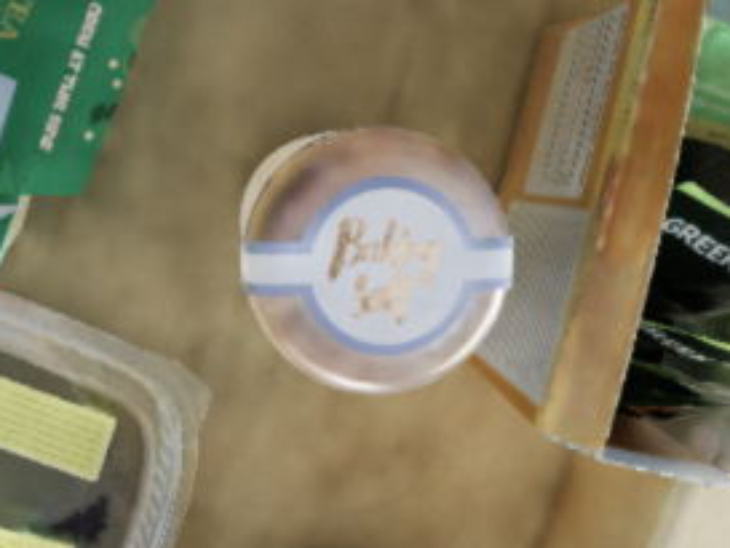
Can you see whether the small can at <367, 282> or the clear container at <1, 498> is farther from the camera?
The clear container.
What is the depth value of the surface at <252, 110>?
33.0 cm.
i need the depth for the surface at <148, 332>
33.6 cm.
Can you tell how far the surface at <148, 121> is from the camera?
32.5 cm.
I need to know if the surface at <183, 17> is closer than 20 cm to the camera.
No.
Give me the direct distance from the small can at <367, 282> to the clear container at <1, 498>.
16.1 cm.
